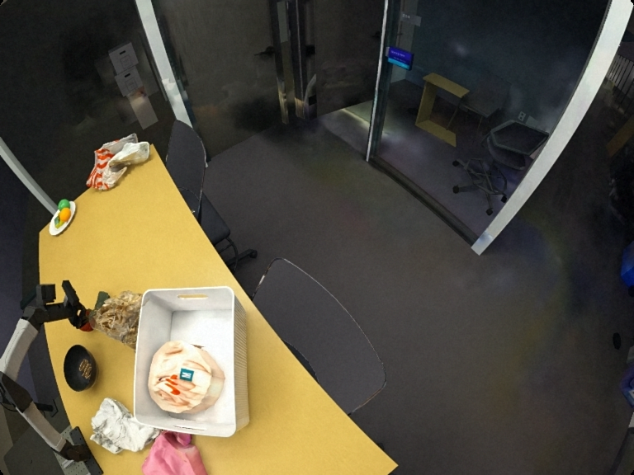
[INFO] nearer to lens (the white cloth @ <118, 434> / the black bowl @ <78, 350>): The white cloth
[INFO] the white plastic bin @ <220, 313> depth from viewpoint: 0.79 m
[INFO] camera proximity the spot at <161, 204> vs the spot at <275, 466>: The spot at <275, 466>
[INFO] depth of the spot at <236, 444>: 0.58 m
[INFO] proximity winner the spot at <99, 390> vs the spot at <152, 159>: The spot at <99, 390>
